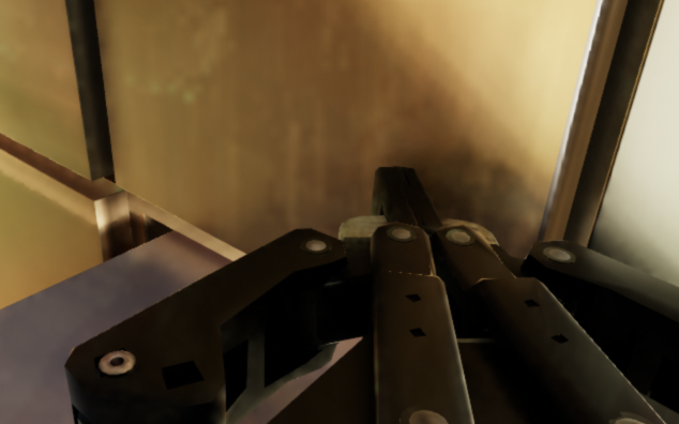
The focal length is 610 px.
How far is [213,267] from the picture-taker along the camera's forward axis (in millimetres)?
270

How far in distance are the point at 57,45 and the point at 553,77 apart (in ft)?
0.696

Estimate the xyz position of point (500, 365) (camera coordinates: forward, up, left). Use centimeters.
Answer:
(9.9, -2.4, -2.5)

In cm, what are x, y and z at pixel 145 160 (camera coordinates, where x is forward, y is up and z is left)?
(26.1, 2.3, 8.5)

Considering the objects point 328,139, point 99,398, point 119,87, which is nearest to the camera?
point 99,398

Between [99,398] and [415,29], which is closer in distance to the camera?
[99,398]

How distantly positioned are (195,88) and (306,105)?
0.055 m

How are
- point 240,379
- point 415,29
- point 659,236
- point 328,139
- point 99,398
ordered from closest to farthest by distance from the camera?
1. point 99,398
2. point 240,379
3. point 659,236
4. point 415,29
5. point 328,139

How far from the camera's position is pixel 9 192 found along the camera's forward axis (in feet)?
1.148

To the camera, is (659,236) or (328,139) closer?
(659,236)

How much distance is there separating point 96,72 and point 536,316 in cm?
23.2

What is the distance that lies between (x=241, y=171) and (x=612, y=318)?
0.446 ft

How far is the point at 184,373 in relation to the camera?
3.45 inches

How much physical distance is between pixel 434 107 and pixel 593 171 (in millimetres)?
47

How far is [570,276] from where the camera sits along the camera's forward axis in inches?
4.76

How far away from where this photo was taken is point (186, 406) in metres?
0.080

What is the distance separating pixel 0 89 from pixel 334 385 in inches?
11.69

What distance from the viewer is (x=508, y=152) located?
15.6cm

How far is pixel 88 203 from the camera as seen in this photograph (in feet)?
0.960

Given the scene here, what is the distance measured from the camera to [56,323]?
0.227m

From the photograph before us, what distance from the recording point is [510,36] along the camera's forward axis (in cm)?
14.6

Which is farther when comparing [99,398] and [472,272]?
[472,272]

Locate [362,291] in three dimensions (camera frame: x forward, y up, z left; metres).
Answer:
(0.124, -0.016, -0.004)
